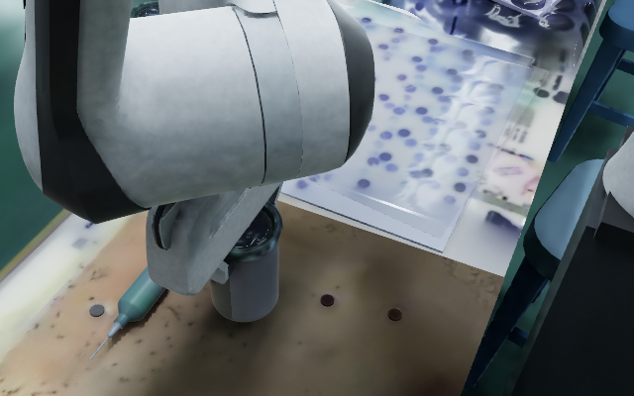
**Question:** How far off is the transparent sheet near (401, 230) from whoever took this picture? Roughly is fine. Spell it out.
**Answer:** Seventy-five centimetres

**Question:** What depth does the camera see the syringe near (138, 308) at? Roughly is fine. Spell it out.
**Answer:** Sixty-four centimetres

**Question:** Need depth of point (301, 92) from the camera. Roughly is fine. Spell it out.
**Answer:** Thirty-six centimetres

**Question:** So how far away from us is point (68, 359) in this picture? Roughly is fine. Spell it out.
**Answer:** Sixty-three centimetres

